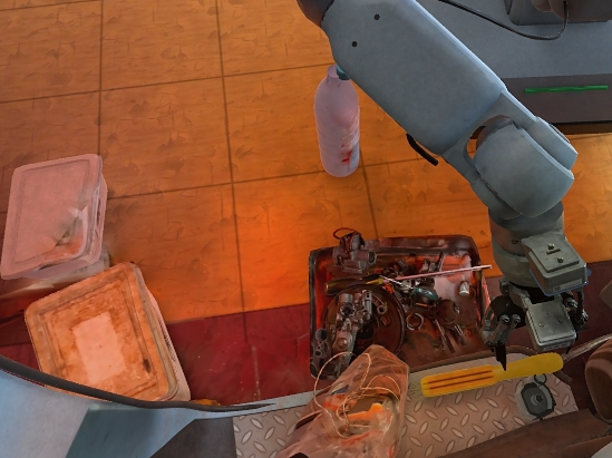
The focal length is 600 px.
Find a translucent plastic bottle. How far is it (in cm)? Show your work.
Position in the image: (333, 155)
Edges: (315, 123), (358, 118)
Span in pixels = sqrt((358 - 315)^2 + (123 - 118)^2) = 43 px
Physical span: about 8.0 cm
Distance = focal length * physical span / span in pixels = 600 * 8.0 / 43 = 111.6 cm
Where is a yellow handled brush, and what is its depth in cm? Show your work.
Position in the image: (467, 382)
Edges: (413, 392), (562, 363)
Span in pixels = sqrt((562 - 413)^2 + (392 - 363)^2) = 152 px
Physical span: about 20.8 cm
Distance = focal length * physical span / span in pixels = 600 * 20.8 / 152 = 82.1 cm
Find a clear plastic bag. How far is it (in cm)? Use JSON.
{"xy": [333, 418], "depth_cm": 79.1}
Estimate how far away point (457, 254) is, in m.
1.211
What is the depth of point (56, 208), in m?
1.083
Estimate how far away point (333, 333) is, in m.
1.077
